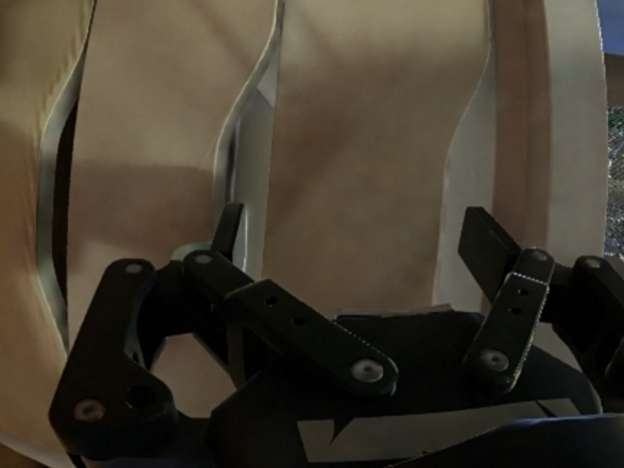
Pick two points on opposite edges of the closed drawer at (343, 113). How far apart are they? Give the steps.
Real size ~ 8.3 cm
Opposite edges: (274, 107), (459, 124)
Apparent size = sqrt((459 - 274)**2 + (124 - 107)**2) = 186 px
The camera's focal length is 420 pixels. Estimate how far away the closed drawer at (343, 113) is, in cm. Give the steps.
Distance from the camera = focal length * real size / apparent size = 420 * 8.3 / 186 = 18.7 cm
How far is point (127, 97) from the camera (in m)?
0.190
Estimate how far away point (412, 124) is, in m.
0.179
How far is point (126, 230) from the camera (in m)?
0.188
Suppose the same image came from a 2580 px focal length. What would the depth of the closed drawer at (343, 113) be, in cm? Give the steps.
Distance from the camera = focal length * real size / apparent size = 2580 * 8.3 / 186 = 115.1 cm
